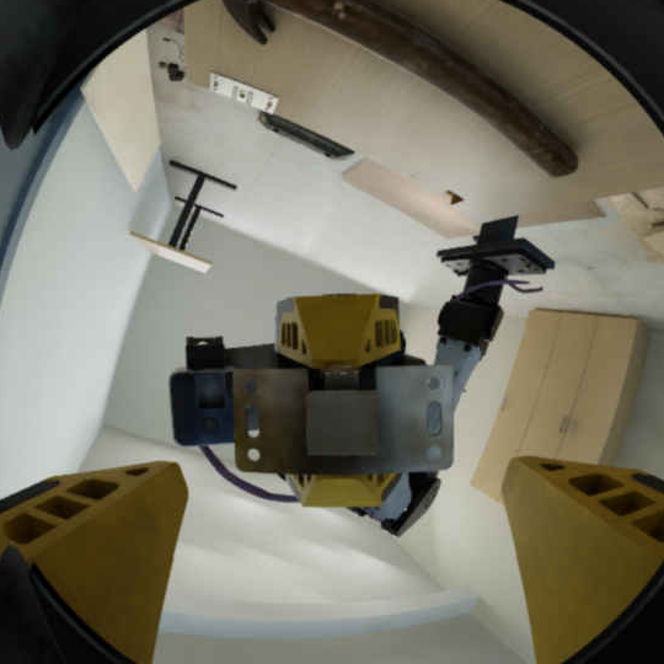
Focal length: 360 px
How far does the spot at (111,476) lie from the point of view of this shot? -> 3.0 in
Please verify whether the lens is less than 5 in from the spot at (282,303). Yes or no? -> No
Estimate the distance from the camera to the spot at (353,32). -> 6.7 in
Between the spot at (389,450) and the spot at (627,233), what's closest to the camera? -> The spot at (389,450)
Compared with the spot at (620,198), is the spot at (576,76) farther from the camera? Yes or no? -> No
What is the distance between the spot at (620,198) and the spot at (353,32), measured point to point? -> 59.7 in
